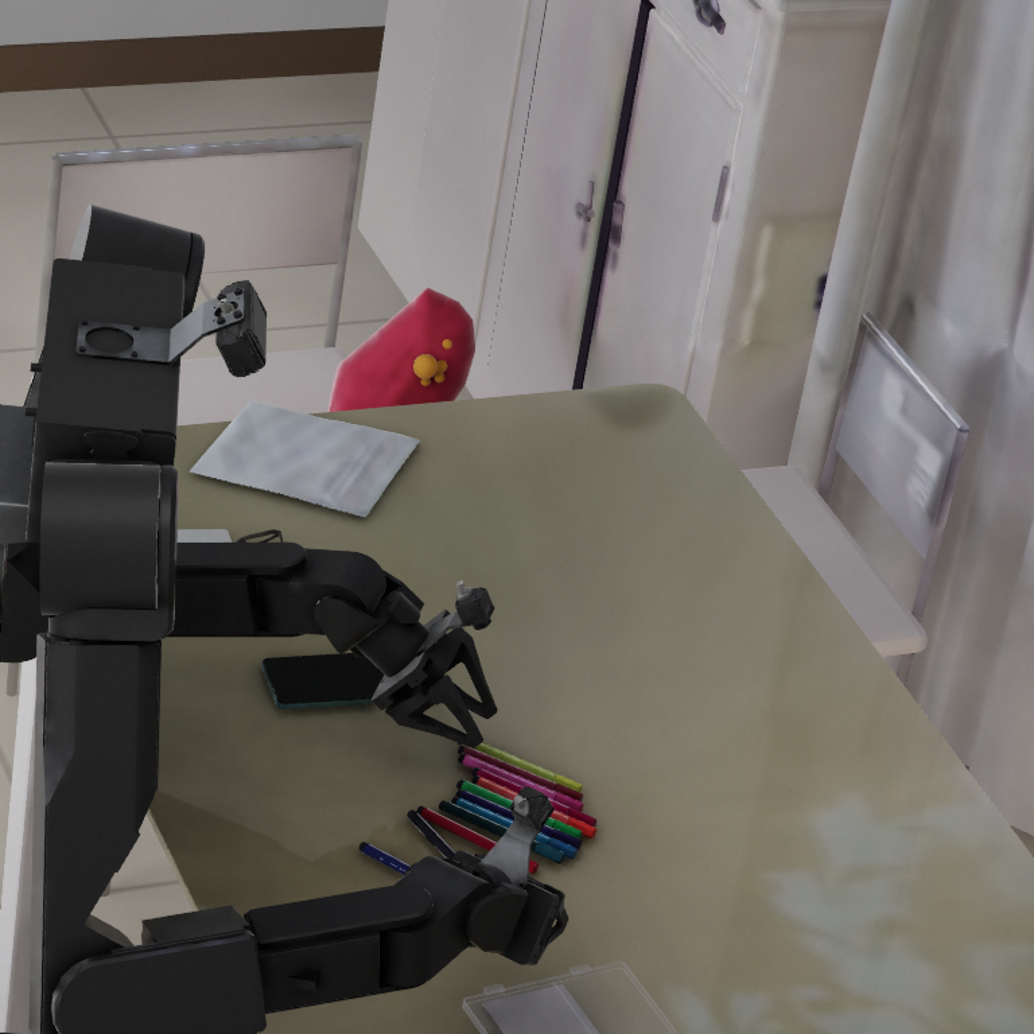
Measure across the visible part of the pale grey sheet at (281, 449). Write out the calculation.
Real size ≈ 18.8 cm
Endpoints: (219, 434), (391, 477)
Size in the image = √((391 - 219)² + (477 - 434)²) = 177 px
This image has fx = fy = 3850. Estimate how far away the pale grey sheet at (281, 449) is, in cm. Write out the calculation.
Distance = focal length × real size / size in the image = 3850 × 18.8 / 177 = 408.9 cm
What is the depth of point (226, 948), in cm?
303.6
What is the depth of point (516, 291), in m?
5.396
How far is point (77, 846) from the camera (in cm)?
301.4
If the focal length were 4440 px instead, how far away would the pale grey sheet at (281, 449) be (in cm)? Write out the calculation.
Distance = focal length × real size / size in the image = 4440 × 18.8 / 177 = 471.6 cm
